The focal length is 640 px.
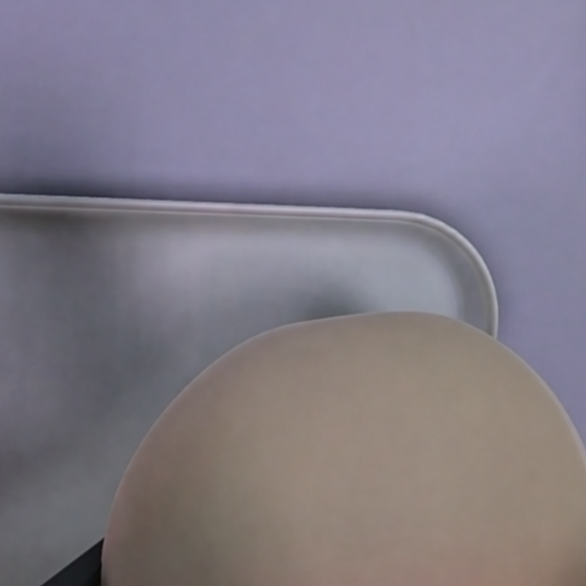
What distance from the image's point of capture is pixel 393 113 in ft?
0.533

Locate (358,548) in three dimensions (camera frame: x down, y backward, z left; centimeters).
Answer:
(2.8, -6.8, -0.7)

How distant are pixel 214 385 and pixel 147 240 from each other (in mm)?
73

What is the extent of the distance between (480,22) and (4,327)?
0.455 feet

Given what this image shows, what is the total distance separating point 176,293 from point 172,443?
0.075m

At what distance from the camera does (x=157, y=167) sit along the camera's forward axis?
155mm

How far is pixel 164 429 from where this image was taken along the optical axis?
0.091 meters

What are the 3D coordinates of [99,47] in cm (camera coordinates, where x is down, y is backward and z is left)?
(-5.5, -14.9, 4.3)

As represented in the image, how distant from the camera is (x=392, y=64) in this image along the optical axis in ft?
0.527

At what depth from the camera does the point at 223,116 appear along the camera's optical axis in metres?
0.156

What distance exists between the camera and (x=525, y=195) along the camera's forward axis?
17.2 cm

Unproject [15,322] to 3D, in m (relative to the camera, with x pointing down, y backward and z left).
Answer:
(0.007, -0.152, 0.064)

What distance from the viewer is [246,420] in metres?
0.081

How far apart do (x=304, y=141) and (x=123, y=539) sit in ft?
0.350

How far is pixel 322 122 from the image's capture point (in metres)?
0.160

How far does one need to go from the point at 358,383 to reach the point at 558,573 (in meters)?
0.032

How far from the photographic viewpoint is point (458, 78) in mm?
164
